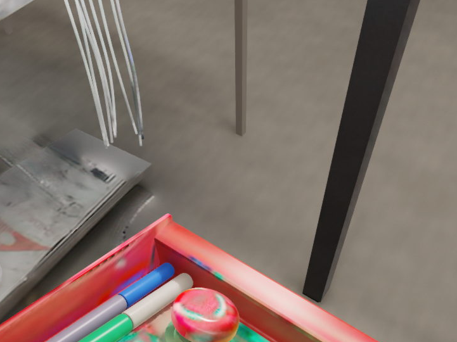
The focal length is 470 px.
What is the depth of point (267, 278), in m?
0.263
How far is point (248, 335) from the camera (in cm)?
26.9
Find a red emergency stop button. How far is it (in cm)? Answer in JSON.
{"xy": [206, 306], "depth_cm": 24.6}
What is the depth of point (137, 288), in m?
0.272
